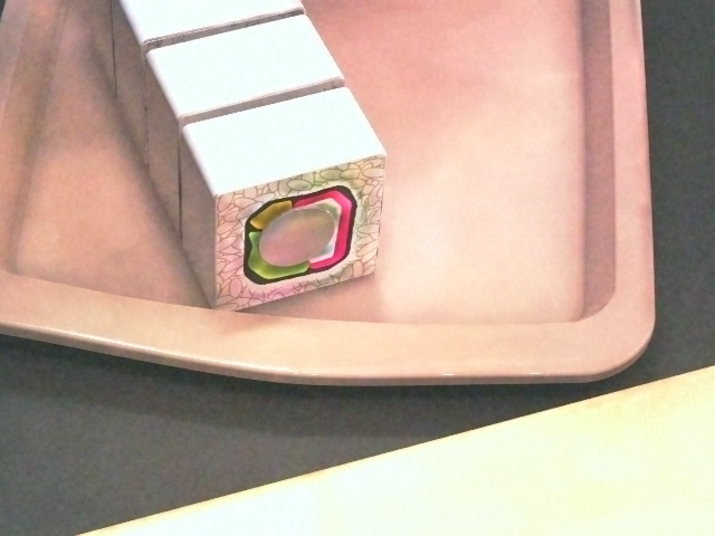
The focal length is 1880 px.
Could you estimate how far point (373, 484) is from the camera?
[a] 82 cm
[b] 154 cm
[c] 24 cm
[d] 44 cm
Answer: c
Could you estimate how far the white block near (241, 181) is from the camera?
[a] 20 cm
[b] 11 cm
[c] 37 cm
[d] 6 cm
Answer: c
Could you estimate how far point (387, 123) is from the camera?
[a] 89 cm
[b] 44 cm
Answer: b
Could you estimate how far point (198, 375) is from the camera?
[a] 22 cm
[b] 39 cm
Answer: b
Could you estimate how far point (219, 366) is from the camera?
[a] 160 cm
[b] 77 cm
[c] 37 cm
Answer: c
